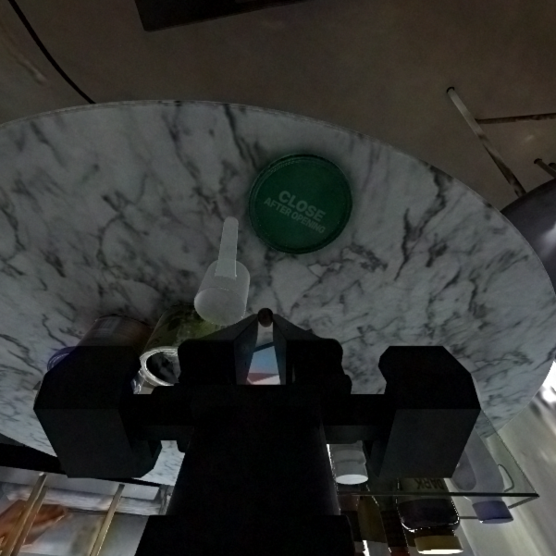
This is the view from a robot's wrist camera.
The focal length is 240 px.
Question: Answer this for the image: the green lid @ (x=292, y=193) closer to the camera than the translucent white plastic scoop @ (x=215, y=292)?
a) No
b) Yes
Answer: b

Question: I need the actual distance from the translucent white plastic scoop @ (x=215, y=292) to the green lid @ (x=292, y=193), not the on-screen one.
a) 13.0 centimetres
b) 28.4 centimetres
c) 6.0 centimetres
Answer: a

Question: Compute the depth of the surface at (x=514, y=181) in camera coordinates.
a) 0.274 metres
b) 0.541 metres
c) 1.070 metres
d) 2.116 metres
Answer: b

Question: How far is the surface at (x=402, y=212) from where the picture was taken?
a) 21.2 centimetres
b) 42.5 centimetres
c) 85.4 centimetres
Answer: a

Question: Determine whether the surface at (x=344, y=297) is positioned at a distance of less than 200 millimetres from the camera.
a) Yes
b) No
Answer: b

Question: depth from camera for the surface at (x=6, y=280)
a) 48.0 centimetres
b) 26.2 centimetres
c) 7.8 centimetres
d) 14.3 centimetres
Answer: b

